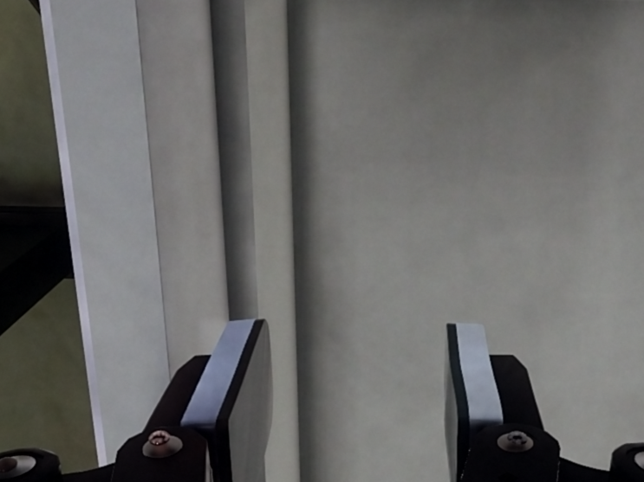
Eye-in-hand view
sideways and up-down fingertip shift to pixel column 640, row 38 (centimeters; use signs: + is right and down) ... (+8.5, -4.2)
sideways move to pixel column 592, row 205 (centimeters; use signs: + is right) ... +7.4
measured depth of pixel column 592, row 205 (centimeters) ... 29.7
distance from camera to pixel column 640, row 38 (centimeters) ... 27.8
